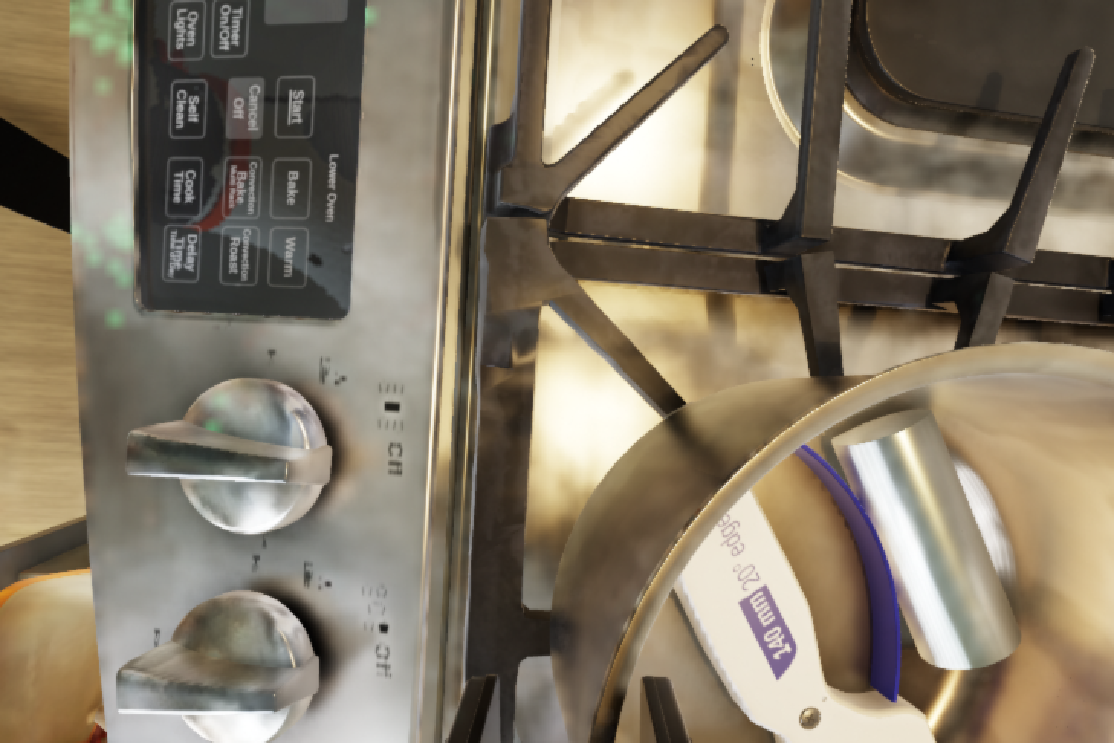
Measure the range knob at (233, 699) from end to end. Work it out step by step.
True size ≈ 4.8 cm
Edges: (171, 636), (273, 740)
Size in pixels = √((273 − 171)² + (740 − 636)²) = 146 px
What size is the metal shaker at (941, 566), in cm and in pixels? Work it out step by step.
True size ≈ 8.2 cm
Edges: (880, 417), (983, 666)
Size in pixels = √((983 − 880)² + (666 − 417)²) = 269 px
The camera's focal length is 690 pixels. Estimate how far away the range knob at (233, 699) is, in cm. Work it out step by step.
Distance = focal length × true size / size in pixels = 690 × 4.8 / 146 = 22.7 cm
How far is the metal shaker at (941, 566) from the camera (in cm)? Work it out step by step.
Distance = focal length × true size / size in pixels = 690 × 8.2 / 269 = 21.0 cm
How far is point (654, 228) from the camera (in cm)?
25.0
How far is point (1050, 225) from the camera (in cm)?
33.1
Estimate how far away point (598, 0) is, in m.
0.289
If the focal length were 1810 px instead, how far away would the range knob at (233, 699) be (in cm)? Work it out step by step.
Distance = focal length × true size / size in pixels = 1810 × 4.8 / 146 = 59.5 cm
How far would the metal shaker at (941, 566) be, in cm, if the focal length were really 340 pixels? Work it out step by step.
Distance = focal length × true size / size in pixels = 340 × 8.2 / 269 = 10.4 cm
